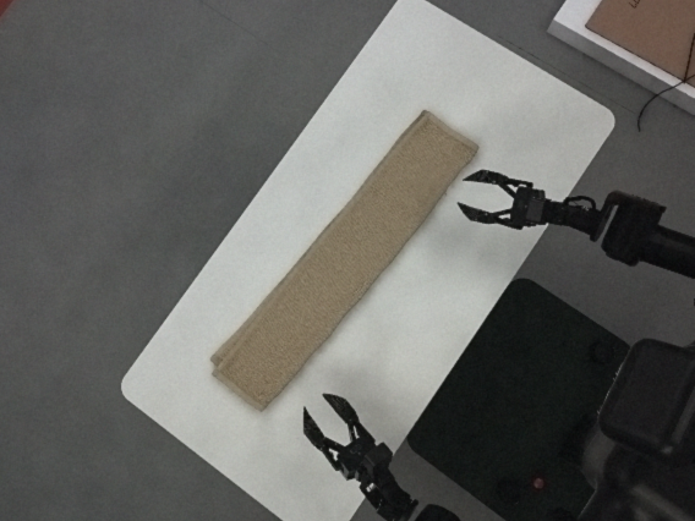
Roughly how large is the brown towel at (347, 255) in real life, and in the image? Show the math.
True size ≈ 79.2 cm
Endpoints: (232, 391), (454, 131)
Size in pixels = √((454 − 232)² + (391 − 131)²) = 342 px
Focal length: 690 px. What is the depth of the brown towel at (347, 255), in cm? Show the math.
Depth = focal length × true size ÷ size in pixels = 690 × 79.2 ÷ 342 = 159.8 cm
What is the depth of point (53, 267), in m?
2.52
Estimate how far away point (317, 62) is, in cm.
255.2
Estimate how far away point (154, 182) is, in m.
2.53
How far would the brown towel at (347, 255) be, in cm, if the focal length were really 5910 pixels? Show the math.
Depth = focal length × true size ÷ size in pixels = 5910 × 79.2 ÷ 342 = 1368.6 cm
